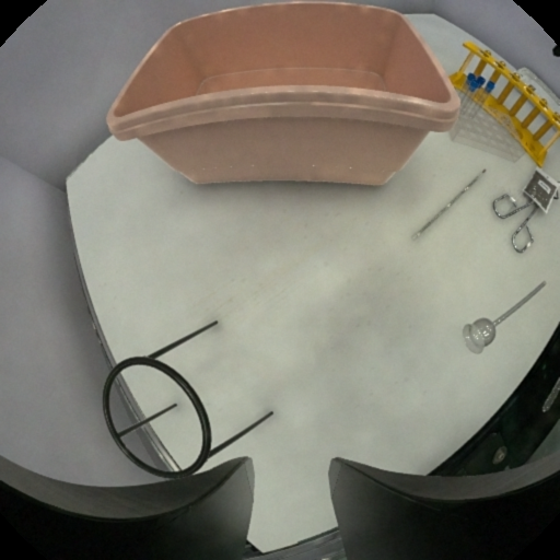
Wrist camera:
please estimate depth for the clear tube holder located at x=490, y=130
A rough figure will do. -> 22 centimeters
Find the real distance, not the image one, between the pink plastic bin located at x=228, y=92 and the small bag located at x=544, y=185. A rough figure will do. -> 45 centimeters
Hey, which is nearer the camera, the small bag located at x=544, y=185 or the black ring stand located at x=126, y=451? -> the black ring stand
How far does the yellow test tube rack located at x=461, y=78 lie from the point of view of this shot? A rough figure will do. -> 27 centimeters
